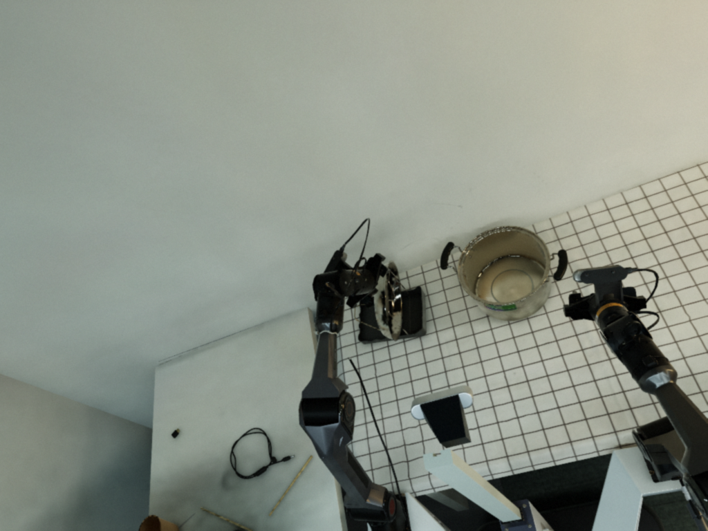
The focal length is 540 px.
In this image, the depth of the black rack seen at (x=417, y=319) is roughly 4.9 ft.
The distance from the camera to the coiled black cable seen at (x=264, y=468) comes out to 4.8 ft.
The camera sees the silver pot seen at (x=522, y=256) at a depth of 4.8 ft.
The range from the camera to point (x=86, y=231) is 4.2 ft.
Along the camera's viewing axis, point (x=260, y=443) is 5.0 ft out.
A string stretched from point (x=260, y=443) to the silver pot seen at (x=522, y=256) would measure 2.9 ft.
